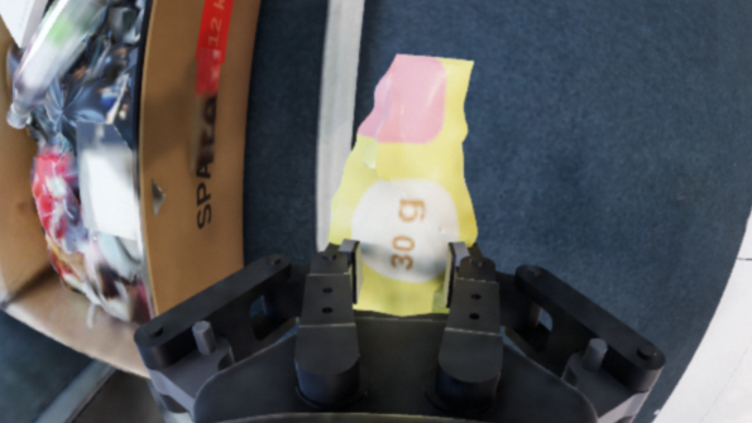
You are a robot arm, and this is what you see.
Q: how far are the fingertips from the red plastic bag @ (52, 184)? Tell me briefly.
I'd put it at 393 mm.

Which direction and how far sideways to align the fingertips with the clear plastic bottle @ (58, 22)? Tell me briefly.
It's 310 mm left.

What's the z-distance of the clear plastic bottle @ (58, 22) from the camera? Tell me briefly.
That's 179 mm.

For the hand to aim right at the clear plastic bottle @ (58, 22), up or down according to its camera? Tell me briefly.
Up, toward the clear plastic bottle @ (58, 22).

